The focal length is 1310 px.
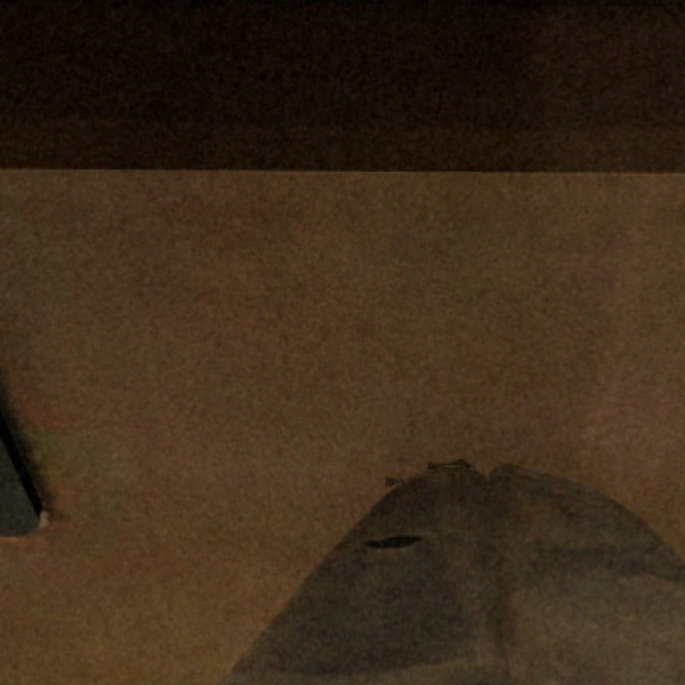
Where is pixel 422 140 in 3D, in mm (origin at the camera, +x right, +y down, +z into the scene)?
(6, -15, 94)

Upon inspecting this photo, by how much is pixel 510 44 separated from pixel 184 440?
1.93 inches

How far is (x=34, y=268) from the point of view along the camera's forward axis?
103mm

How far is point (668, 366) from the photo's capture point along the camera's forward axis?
0.111 metres

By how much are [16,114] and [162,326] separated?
0.071ft

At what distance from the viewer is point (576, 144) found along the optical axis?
9.3cm

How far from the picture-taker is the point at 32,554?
5.70 inches

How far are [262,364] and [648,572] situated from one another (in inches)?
2.02

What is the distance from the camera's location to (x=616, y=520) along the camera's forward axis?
0.079m

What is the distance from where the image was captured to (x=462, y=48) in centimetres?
10.0

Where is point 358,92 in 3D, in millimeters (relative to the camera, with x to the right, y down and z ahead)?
(1, -19, 97)

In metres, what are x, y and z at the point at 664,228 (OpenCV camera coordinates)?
(0.024, -0.008, 0.096)

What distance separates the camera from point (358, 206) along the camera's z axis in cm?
9.6

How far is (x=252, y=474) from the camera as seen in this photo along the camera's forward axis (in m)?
0.129

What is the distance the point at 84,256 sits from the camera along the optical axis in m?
0.102
